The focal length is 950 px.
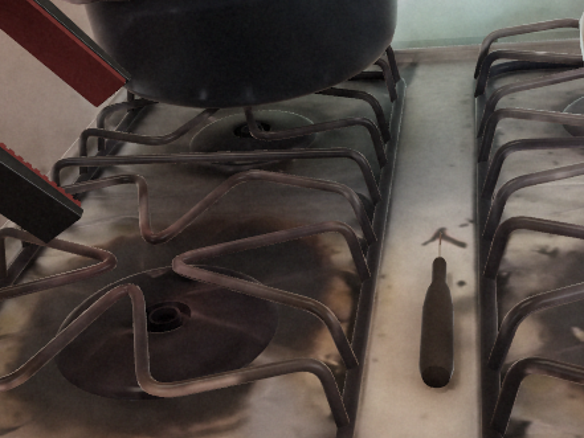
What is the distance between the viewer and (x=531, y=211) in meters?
0.540

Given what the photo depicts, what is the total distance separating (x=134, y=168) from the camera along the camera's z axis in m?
0.651

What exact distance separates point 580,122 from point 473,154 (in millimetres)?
84

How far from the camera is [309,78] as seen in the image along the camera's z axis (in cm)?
59.6

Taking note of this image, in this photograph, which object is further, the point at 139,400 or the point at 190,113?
the point at 190,113

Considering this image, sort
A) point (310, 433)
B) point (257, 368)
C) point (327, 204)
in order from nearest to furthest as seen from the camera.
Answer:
1. point (257, 368)
2. point (310, 433)
3. point (327, 204)

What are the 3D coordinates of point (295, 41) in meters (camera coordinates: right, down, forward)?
(0.002, -0.109, 0.577)

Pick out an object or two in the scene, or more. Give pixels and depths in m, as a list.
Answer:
- dark burner grate [343,412]: 0.386 m
- dark handled awl [437,299]: 0.447 m

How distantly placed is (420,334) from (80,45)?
8.10 inches

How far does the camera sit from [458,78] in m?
0.732

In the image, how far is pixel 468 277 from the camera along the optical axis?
48.7cm

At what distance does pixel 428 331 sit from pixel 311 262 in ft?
0.346

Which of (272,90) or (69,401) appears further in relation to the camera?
(272,90)

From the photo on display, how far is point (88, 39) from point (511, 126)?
0.325 m

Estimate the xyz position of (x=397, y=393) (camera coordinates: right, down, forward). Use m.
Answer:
(0.046, 0.075, 0.413)

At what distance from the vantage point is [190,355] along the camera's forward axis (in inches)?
17.53

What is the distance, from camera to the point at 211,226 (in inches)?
22.24

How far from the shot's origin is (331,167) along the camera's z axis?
0.618 meters
